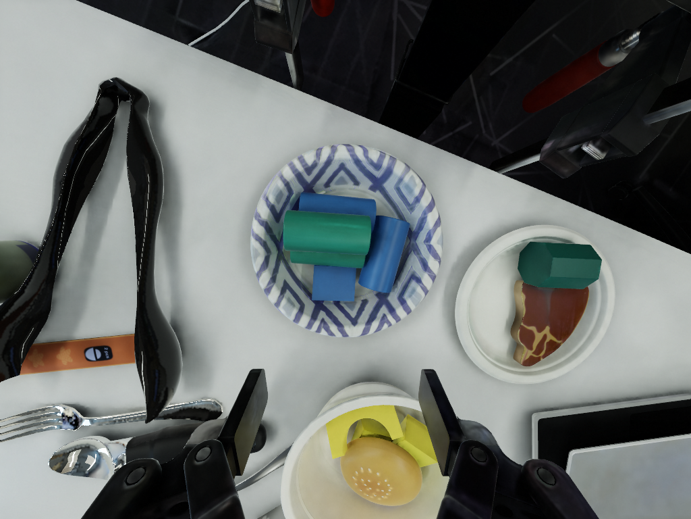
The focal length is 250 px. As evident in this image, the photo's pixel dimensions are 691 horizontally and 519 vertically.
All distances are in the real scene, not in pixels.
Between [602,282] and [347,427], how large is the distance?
0.868ft

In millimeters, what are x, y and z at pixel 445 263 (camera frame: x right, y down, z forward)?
(94, 4, 236)

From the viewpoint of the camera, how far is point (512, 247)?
0.744 ft

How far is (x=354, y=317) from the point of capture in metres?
0.208

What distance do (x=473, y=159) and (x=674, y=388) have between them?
0.888 meters

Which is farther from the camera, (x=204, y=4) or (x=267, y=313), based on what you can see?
(x=204, y=4)

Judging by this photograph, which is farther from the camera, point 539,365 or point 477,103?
point 477,103

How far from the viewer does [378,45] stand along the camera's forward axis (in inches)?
35.49

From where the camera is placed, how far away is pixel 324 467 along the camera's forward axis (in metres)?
0.240

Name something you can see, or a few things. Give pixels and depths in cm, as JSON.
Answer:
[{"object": "silver fork", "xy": [75, 418], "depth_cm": 22.7}, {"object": "orange strip", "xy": [115, 346], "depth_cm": 22.4}, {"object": "toy burger bun", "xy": [371, 465], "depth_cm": 21.0}, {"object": "green block", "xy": [534, 258], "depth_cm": 21.5}, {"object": "brown toy steak", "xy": [546, 308], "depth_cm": 23.1}, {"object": "blue block", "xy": [389, 244], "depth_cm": 19.6}]

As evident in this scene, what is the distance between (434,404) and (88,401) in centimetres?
31.5

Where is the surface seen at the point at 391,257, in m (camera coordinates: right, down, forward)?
(0.037, -0.001, 0.198)

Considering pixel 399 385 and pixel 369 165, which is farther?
pixel 399 385

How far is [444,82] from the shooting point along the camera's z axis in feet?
0.938

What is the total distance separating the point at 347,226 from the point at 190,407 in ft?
0.757

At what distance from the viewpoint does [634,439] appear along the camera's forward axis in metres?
0.253

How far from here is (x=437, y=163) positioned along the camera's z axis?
22.4 centimetres

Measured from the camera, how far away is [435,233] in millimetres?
193
